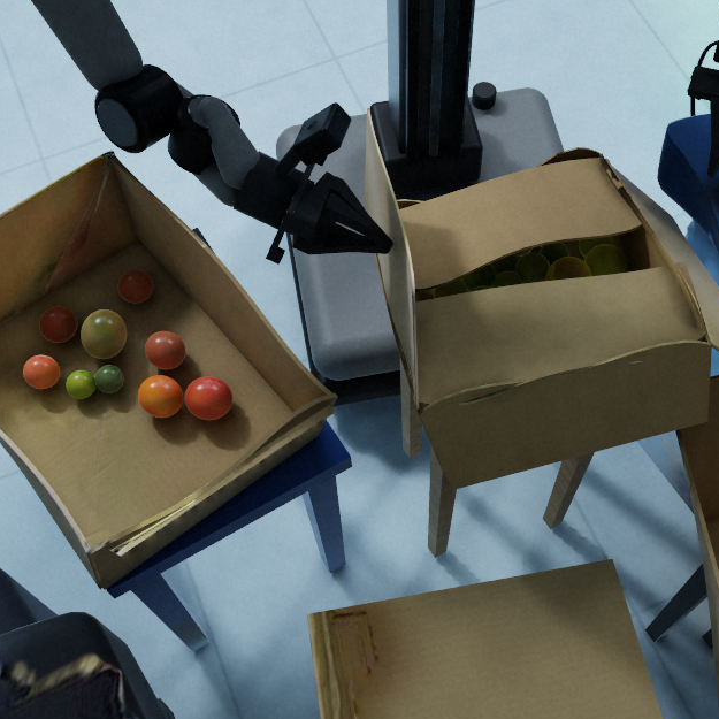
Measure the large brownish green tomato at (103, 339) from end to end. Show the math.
True span ≈ 5.7 cm
Edge pixels: (103, 309), (103, 358)
Span in the image = 358 − 309 = 49 px
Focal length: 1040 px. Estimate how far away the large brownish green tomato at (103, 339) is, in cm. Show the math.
Depth = focal length × true span ÷ span in the image = 1040 × 5.7 ÷ 49 = 121.0 cm
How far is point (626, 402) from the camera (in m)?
0.97
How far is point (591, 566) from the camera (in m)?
1.01
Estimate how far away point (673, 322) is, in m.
0.96
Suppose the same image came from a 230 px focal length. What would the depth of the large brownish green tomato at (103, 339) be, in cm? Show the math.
Depth = focal length × true span ÷ span in the image = 230 × 5.7 ÷ 49 = 26.8 cm
